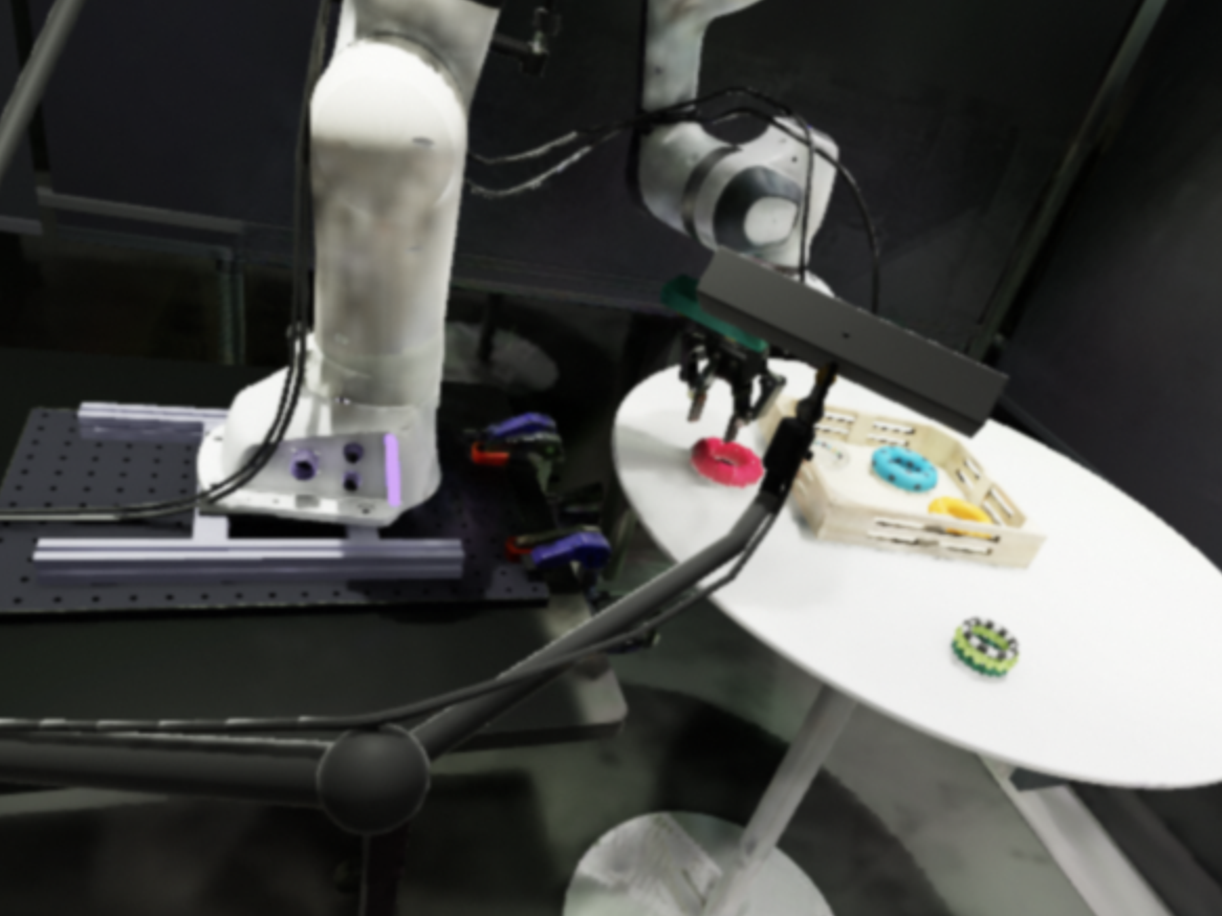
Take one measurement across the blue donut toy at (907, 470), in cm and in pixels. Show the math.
True span ≈ 9.8 cm
Opposite edges: (872, 453), (936, 485)
Apparent span = √((936 - 872)² + (485 - 453)²) = 72 px
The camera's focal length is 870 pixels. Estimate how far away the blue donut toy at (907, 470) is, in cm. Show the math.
Distance from the camera = focal length × true span / apparent span = 870 × 9.8 / 72 = 118.4 cm
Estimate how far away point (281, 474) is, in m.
0.785
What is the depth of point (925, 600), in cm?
98.6
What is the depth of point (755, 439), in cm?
121.3
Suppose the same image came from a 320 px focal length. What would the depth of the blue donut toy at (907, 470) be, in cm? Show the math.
Distance from the camera = focal length × true span / apparent span = 320 × 9.8 / 72 = 43.6 cm
